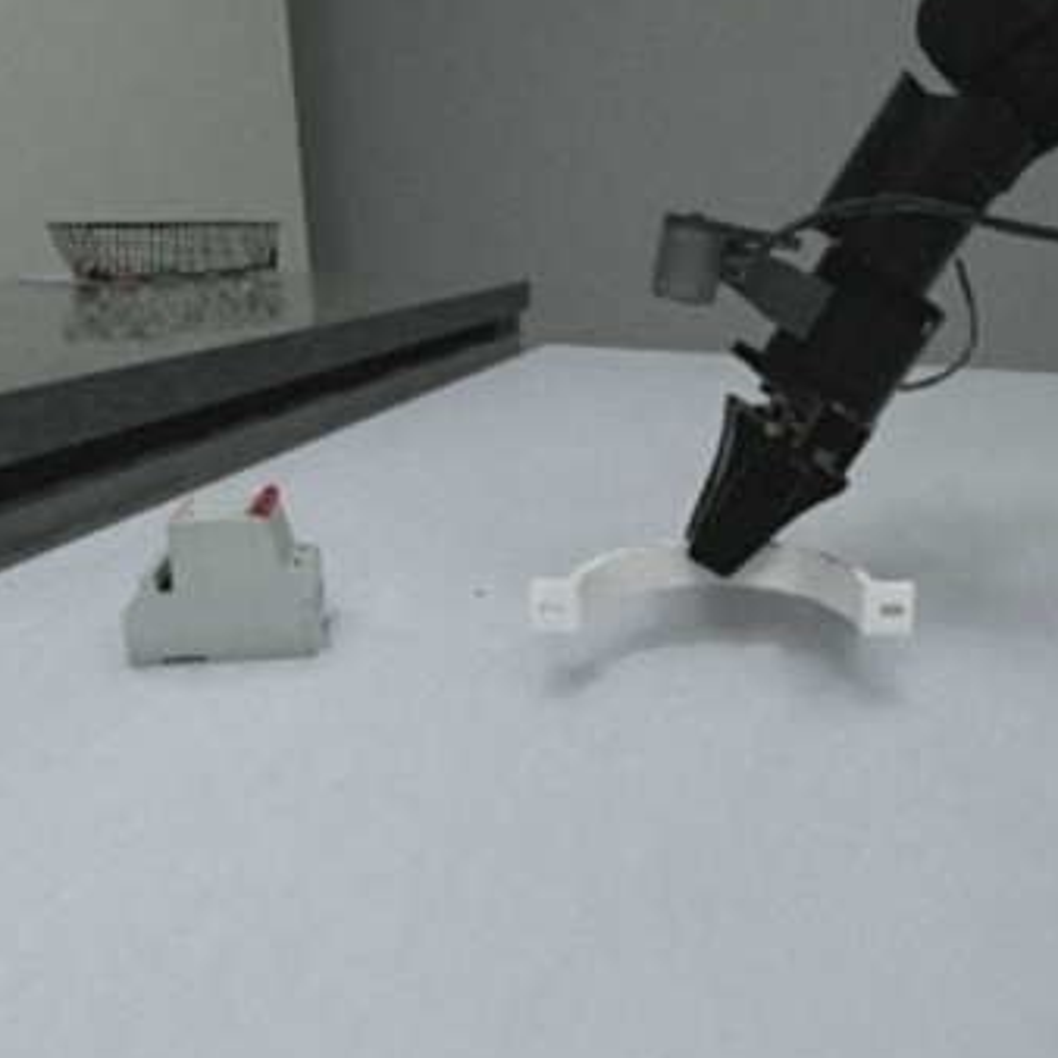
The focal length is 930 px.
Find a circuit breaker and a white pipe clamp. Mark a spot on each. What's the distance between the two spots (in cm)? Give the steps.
Circuit breaker: pixel (239, 577), depth: about 39.2 cm
White pipe clamp: pixel (849, 596), depth: about 37.2 cm
Offset across the image: about 25.2 cm
Depth offset = 39.2 - 37.2 = 2.0 cm
Total distance = sqrt(offset across the image^2 + depth offset^2) = sqrt(25.2^2 + 2.0^2) = 25.3 cm
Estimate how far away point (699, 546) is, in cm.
40.1
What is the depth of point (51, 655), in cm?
40.8
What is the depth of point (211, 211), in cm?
162.0
